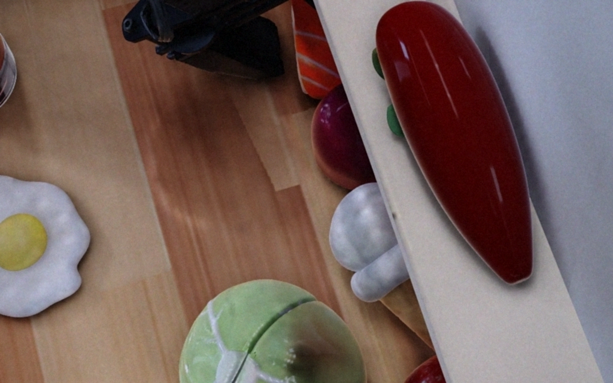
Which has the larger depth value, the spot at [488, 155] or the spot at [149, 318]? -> The spot at [149, 318]
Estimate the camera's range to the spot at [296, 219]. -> 19.0 inches
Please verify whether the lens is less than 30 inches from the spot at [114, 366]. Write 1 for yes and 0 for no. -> 1
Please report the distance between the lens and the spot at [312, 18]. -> 18.8 inches
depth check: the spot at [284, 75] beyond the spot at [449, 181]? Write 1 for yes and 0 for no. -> 1
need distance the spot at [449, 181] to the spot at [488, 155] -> 0.5 inches
